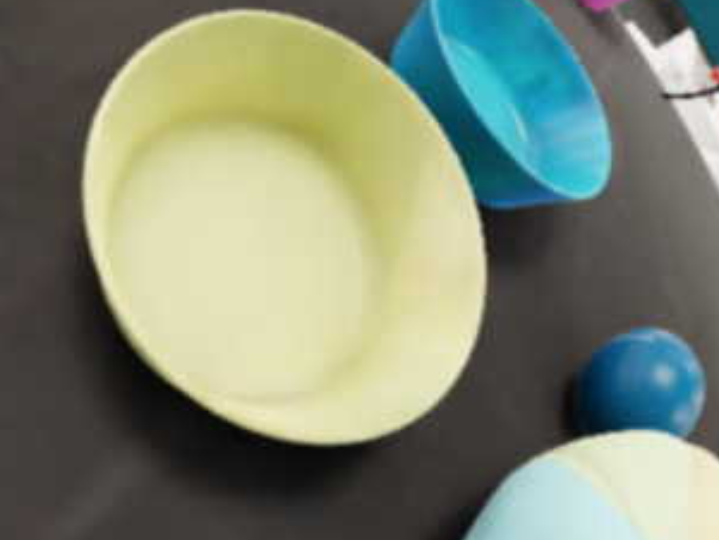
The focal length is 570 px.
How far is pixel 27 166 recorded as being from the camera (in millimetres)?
141

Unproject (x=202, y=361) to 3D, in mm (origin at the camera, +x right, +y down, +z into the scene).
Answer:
(-44, 26, 155)

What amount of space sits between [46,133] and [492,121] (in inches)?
8.26

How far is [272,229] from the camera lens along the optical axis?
0.181m

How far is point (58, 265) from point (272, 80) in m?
0.085

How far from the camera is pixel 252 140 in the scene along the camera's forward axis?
0.185 metres

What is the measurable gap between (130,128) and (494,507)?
0.146 metres

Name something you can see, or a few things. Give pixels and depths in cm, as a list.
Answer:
- yellow bowl (293, 284): 18.0 cm

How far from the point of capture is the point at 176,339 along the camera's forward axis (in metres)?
0.152

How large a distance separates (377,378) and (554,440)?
124 millimetres

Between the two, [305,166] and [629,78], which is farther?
[629,78]

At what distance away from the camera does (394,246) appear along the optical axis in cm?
19.2

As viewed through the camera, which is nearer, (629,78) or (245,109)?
(245,109)

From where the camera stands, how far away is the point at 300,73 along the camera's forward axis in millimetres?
169

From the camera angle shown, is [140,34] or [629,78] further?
[629,78]

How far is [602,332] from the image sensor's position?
11.42 inches

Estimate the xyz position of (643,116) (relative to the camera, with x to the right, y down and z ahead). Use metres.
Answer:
(0.247, -0.131, 0.437)

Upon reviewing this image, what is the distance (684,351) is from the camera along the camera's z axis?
21.9 cm
